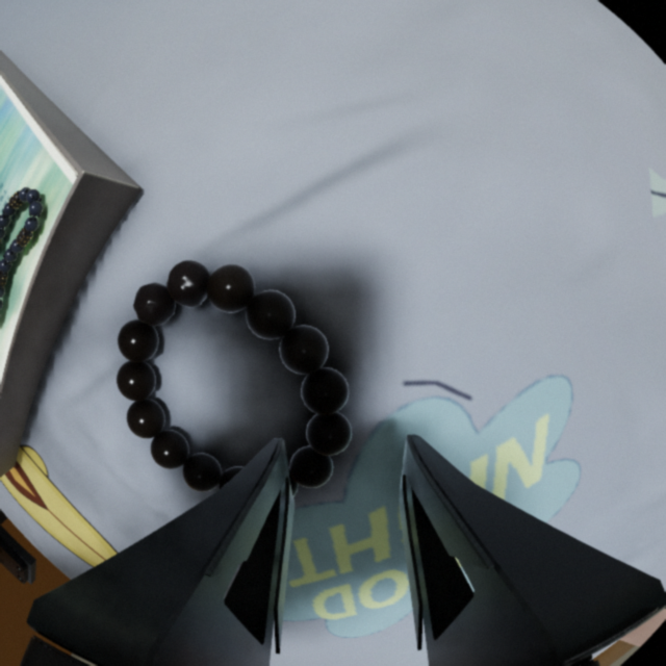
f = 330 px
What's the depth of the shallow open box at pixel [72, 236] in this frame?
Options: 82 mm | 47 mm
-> 82 mm
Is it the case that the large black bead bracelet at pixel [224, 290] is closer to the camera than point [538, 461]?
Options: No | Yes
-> Yes
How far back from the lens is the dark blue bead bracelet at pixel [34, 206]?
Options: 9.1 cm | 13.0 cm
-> 9.1 cm
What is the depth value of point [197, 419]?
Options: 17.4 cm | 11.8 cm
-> 11.8 cm
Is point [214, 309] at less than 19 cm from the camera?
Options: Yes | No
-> Yes
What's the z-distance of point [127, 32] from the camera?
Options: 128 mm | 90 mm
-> 90 mm
